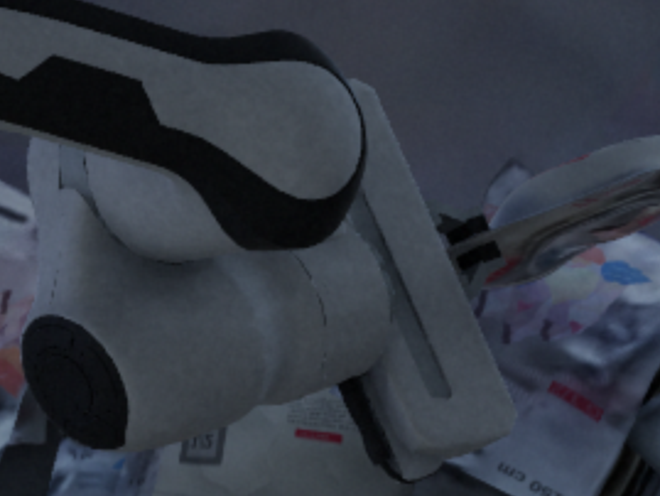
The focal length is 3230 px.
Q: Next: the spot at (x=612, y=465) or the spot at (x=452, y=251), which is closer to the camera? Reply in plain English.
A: The spot at (x=452, y=251) is in front.
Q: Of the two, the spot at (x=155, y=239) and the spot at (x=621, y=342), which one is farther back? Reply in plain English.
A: The spot at (x=621, y=342) is the more distant one.
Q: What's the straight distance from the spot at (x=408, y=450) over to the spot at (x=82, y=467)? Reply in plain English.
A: That's roughly 0.67 metres.
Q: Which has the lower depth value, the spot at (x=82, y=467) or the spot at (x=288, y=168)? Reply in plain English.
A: Closer: the spot at (x=288, y=168)
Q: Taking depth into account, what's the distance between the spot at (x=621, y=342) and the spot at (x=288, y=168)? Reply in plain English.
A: I get 0.72 metres.
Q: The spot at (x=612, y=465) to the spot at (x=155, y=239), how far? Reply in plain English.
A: Straight line: 0.65 metres.
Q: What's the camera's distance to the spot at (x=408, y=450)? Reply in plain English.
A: Depth: 1.62 metres.
